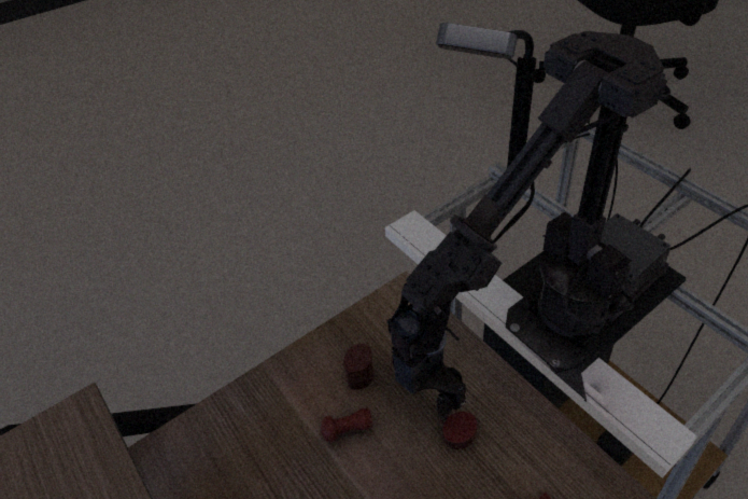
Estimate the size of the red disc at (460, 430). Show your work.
Physical size ~ 3.8 cm
Edges: (442, 430), (476, 430)
Size in pixels = 476 - 442 = 34 px
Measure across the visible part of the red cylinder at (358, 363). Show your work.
Physical size ~ 5.3 cm
Edges: (355, 344), (362, 388)
Size in pixels = sqrt((362 - 355)**2 + (388 - 344)**2) = 45 px
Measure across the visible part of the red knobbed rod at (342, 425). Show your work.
Physical size ~ 5.8 cm
Edges: (320, 431), (372, 418)
Size in pixels = sqrt((372 - 320)**2 + (431 - 418)**2) = 54 px
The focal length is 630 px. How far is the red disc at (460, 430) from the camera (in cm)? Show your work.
Distance from the camera = focal length * physical size / size in pixels = 630 * 3.8 / 34 = 70.4 cm
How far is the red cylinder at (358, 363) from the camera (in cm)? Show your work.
Distance from the camera = focal length * physical size / size in pixels = 630 * 5.3 / 45 = 74.2 cm
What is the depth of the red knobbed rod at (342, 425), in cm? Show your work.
Distance from the camera = focal length * physical size / size in pixels = 630 * 5.8 / 54 = 67.7 cm
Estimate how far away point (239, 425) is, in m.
0.729
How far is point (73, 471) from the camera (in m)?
0.563
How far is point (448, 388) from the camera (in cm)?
64.0
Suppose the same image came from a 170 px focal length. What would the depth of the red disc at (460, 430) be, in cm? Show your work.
Distance from the camera = focal length * physical size / size in pixels = 170 * 3.8 / 34 = 19.0 cm
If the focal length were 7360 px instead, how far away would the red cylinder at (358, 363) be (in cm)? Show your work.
Distance from the camera = focal length * physical size / size in pixels = 7360 * 5.3 / 45 = 866.8 cm
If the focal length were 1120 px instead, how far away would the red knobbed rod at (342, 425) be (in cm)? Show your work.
Distance from the camera = focal length * physical size / size in pixels = 1120 * 5.8 / 54 = 120.3 cm
